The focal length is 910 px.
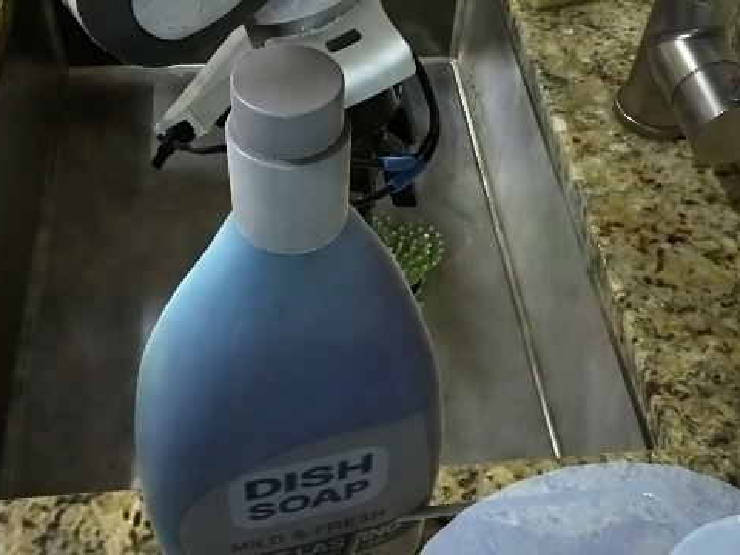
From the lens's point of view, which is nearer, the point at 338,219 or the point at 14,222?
the point at 338,219

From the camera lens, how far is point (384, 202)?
0.801 metres

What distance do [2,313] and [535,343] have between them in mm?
389

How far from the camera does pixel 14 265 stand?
0.674 m

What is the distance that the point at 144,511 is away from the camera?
44.2cm

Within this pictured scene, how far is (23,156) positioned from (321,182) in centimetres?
56.5

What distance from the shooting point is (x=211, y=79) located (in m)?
0.612

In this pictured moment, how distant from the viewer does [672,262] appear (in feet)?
1.847

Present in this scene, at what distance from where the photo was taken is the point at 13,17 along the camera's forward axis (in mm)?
708

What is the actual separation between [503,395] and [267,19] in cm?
31.9

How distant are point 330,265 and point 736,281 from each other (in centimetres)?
38.5

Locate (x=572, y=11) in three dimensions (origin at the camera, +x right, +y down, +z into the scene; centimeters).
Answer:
(16.0, -20.9, 72.2)

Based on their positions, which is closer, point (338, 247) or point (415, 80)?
point (338, 247)

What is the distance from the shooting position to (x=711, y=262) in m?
0.565

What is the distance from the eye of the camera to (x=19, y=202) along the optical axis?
696mm

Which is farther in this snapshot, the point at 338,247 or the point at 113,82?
the point at 113,82

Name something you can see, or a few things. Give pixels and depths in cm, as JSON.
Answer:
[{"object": "blue bottle", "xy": [341, 415], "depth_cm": 28.4}, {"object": "tap", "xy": [686, 90], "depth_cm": 55.4}]

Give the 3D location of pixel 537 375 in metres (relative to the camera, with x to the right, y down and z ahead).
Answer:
(0.126, 0.074, 0.689)
